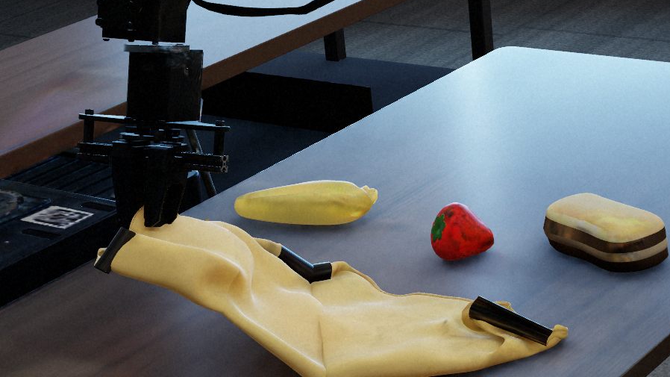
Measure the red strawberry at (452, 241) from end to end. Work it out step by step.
Physical size ≈ 3.8 cm
Opposite edges: (438, 256), (477, 216)
Apparent size = √((477 − 438)² + (256 − 216)²) = 56 px
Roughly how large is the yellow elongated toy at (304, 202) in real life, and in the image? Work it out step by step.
Physical size ≈ 10.7 cm
Opposite edges: (235, 202), (375, 202)
Apparent size = 375 − 235 = 140 px
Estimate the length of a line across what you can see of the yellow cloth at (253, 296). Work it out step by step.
Physical size ≈ 24.1 cm
Opposite edges: (97, 252), (495, 365)
Apparent size = √((495 − 97)² + (365 − 252)²) = 414 px
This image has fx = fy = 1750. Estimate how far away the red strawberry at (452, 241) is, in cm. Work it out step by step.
Distance from the camera = focal length × physical size / apparent size = 1750 × 3.8 / 56 = 118.8 cm
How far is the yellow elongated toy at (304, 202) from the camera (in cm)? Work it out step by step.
Distance from the camera = focal length × physical size / apparent size = 1750 × 10.7 / 140 = 133.8 cm
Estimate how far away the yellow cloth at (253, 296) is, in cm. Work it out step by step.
Distance from the camera = focal length × physical size / apparent size = 1750 × 24.1 / 414 = 101.9 cm
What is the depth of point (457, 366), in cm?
102.8
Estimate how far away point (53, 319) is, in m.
1.17
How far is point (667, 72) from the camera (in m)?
1.56
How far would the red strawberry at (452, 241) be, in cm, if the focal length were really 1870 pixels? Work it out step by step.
Distance from the camera = focal length × physical size / apparent size = 1870 × 3.8 / 56 = 126.9 cm
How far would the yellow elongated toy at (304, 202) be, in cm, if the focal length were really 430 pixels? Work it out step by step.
Distance from the camera = focal length × physical size / apparent size = 430 × 10.7 / 140 = 32.9 cm
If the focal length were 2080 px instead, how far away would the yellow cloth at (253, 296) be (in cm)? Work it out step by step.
Distance from the camera = focal length × physical size / apparent size = 2080 × 24.1 / 414 = 121.1 cm
